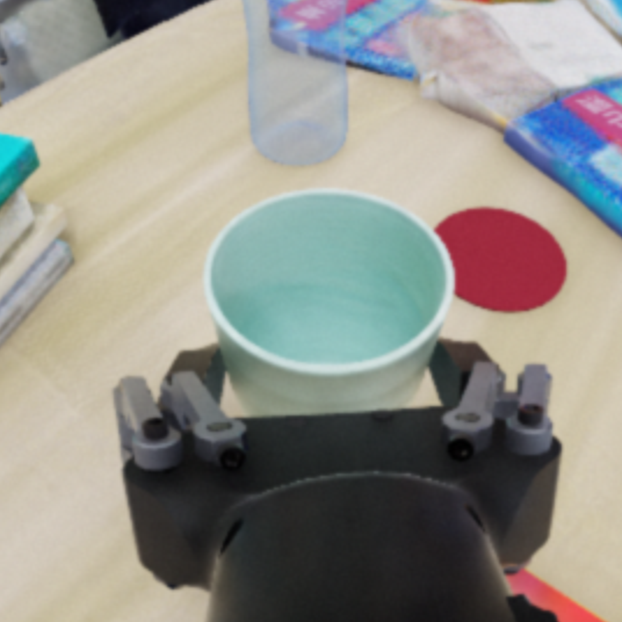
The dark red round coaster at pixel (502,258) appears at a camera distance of 37.6 cm.
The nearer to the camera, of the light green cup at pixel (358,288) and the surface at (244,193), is the light green cup at pixel (358,288).
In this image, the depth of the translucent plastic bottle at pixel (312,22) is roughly 35.1 cm.
